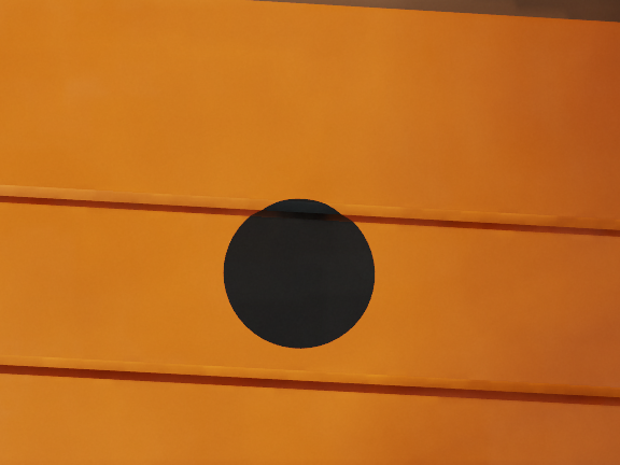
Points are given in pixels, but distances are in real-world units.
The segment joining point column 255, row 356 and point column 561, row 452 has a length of 1.0cm.
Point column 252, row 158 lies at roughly 3.3cm from the camera.
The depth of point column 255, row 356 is 3.2cm.
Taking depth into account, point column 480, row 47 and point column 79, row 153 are 1.4cm apart.
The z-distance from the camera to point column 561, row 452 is 3.2cm.
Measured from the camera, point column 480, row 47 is 3.4cm away.
